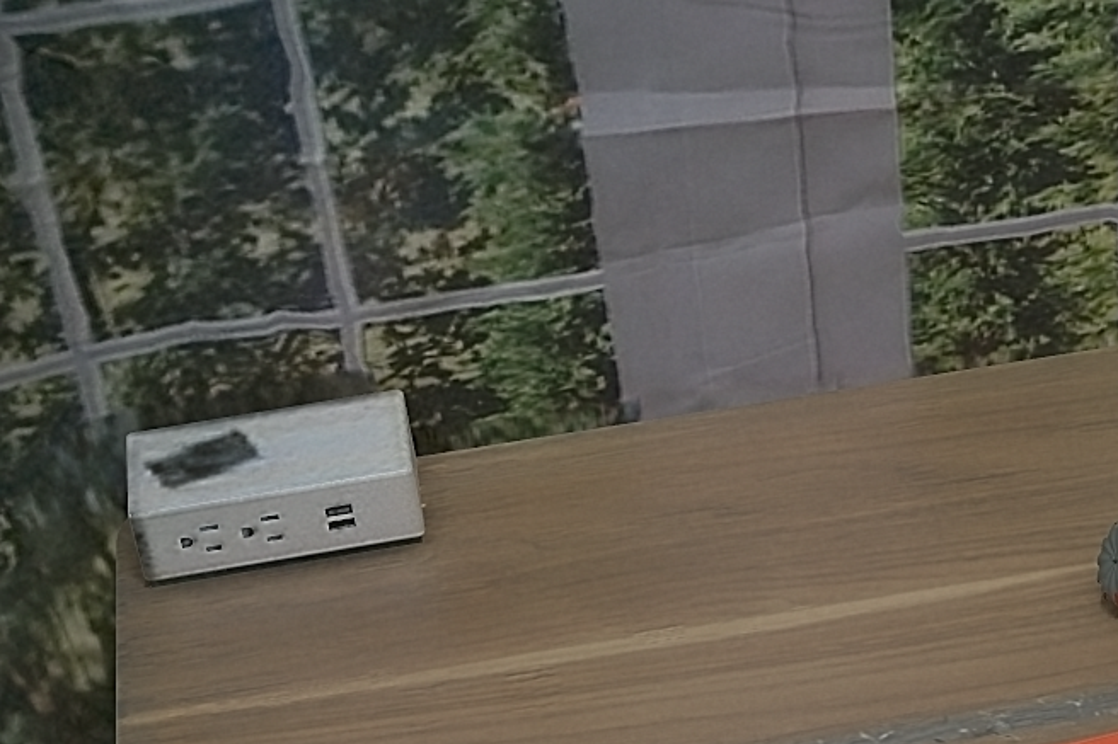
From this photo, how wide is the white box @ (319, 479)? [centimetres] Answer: A grasp on the white box @ (319, 479) requires a jaw opening of about 8 centimeters.
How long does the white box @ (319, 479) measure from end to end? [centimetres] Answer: The length of the white box @ (319, 479) is about 14 centimeters.
